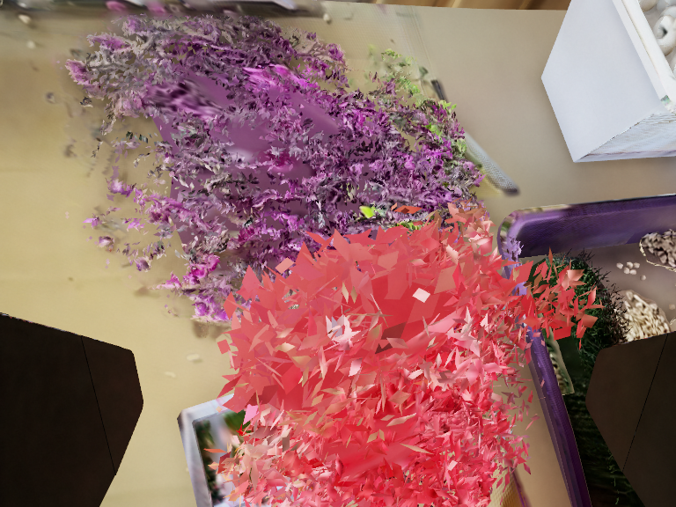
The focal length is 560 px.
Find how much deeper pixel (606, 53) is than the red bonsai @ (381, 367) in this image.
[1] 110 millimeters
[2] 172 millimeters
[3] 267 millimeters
3

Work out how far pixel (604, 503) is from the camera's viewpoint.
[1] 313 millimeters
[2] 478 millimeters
1

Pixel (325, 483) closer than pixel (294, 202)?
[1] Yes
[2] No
1

